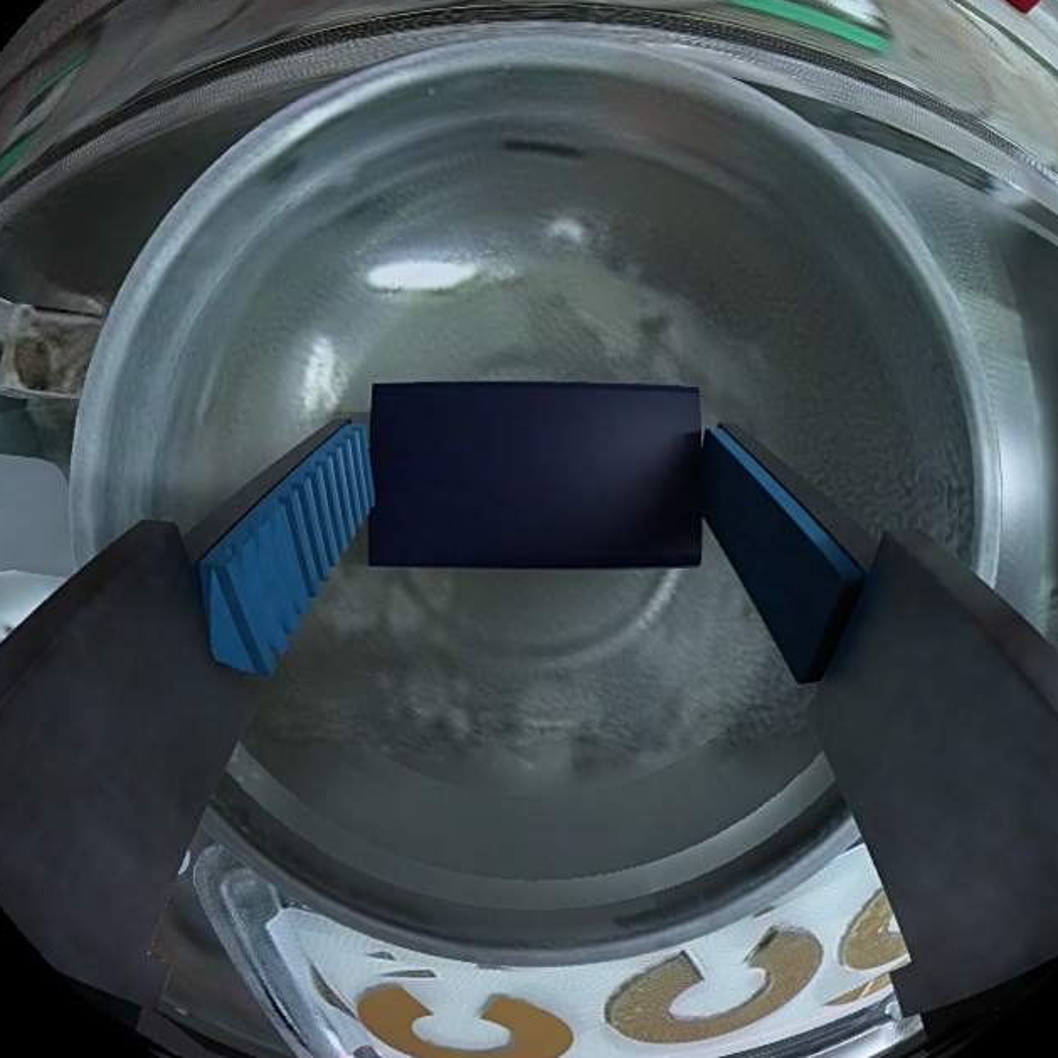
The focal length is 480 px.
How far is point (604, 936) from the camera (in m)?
0.066
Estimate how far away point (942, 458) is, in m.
0.082
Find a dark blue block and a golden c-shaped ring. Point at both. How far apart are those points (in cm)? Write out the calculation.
Dark blue block: pixel (584, 453), depth ≈ 8.8 cm
Golden c-shaped ring: pixel (530, 1023), depth ≈ 9.5 cm
Gap across the image ≈ 20.6 cm
Depth gap = 9.5 - 8.8 = 0.7 cm
Straight-line distance = sqrt(gap across the image^2 + depth gap^2) = sqrt(20.6^2 + 0.7^2) = 20.6 cm
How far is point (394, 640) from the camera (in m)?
0.107
